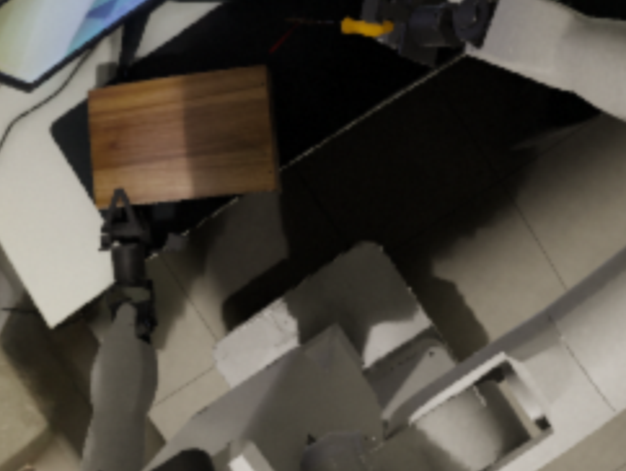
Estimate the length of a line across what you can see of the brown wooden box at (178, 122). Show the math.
True span ≈ 20.5 cm
Endpoints: (174, 78), (187, 199)
Apparent span = sqrt((187 - 174)^2 + (199 - 78)^2) = 122 px
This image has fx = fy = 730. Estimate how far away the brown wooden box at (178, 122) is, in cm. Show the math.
Depth = focal length * true span / apparent span = 730 * 20.5 / 122 = 122.7 cm
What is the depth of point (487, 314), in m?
1.952
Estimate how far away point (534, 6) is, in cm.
72.8
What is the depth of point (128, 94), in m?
1.167
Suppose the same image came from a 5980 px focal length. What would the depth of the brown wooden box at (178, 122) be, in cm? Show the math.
Depth = focal length * true span / apparent span = 5980 * 20.5 / 122 = 1004.8 cm
